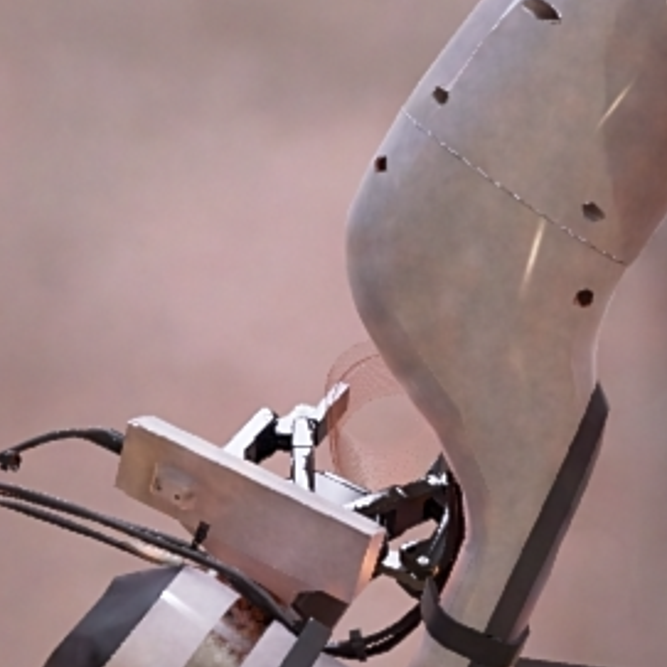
depth from camera for point [513, 623]
Answer in m. Number only.
0.646
how far is point [495, 323] from point [527, 614] in real life
Answer in m. Number only.
0.126
I'm trying to figure out if point [495, 323] or point [345, 515] is closer to the camera. Which?
point [495, 323]
